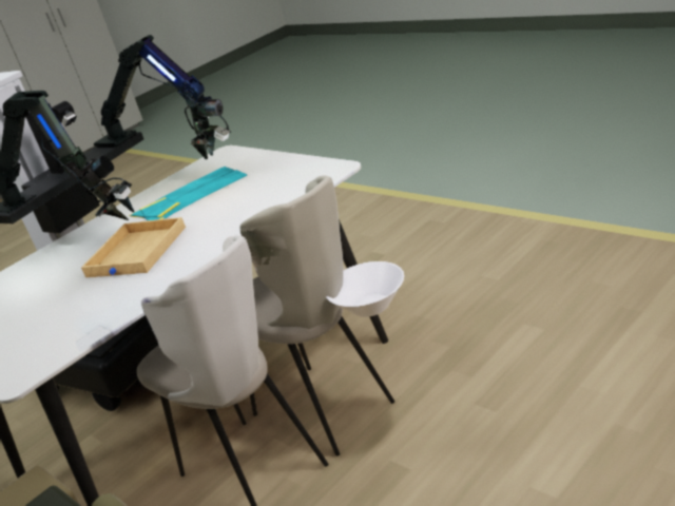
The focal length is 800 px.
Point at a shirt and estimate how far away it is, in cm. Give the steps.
Location: (151, 213)
Edges: (143, 218), (236, 169)
Apparent span = √((236 − 143)² + (218 − 169)²) = 105 px
Actual span ≈ 40.2 cm
Distance = focal length × actual span / apparent span = 800 × 40.2 / 105 = 306.3 cm
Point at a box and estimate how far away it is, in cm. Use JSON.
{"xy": [149, 244], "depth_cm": 263.2}
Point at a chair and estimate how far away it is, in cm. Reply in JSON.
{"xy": [229, 366], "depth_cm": 222.8}
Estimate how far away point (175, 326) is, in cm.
212.1
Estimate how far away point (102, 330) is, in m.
2.21
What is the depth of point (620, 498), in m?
2.22
